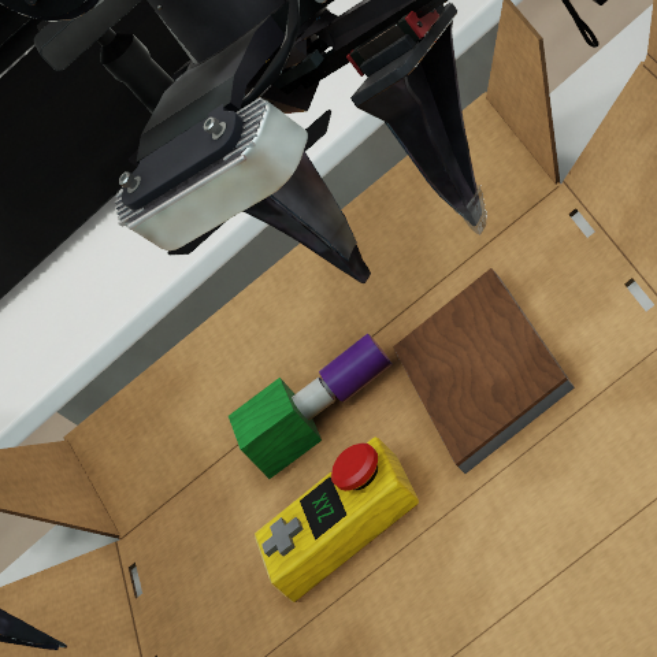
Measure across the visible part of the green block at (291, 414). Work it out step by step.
True span ≈ 5.1 cm
Opposite edges: (242, 452), (329, 387)
Span in the image = √((329 - 242)² + (452 - 387)²) = 109 px
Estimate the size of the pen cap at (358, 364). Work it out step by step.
True span ≈ 3.1 cm
Opposite edges: (329, 388), (381, 347)
Span in the image = √((381 - 329)² + (388 - 347)²) = 66 px
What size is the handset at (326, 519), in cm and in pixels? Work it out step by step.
True span ≈ 7.4 cm
Opposite edges: (265, 569), (399, 462)
Span in the image = √((399 - 265)² + (569 - 462)²) = 171 px
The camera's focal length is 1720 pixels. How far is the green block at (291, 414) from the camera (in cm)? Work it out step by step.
Distance = focal length · true span / span in the image = 1720 · 5.1 / 109 = 80.5 cm
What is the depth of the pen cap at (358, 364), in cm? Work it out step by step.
Distance = focal length · true span / span in the image = 1720 · 3.1 / 66 = 80.8 cm
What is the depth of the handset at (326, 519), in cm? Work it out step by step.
Distance = focal length · true span / span in the image = 1720 · 7.4 / 171 = 74.4 cm
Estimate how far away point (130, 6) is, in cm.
105.7
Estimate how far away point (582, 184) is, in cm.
81.5
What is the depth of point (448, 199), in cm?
67.9
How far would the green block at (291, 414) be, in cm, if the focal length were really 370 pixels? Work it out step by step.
Distance = focal length · true span / span in the image = 370 · 5.1 / 109 = 17.3 cm
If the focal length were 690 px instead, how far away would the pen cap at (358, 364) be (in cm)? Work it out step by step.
Distance = focal length · true span / span in the image = 690 · 3.1 / 66 = 32.4 cm
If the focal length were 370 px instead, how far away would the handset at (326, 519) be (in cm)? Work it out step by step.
Distance = focal length · true span / span in the image = 370 · 7.4 / 171 = 16.0 cm
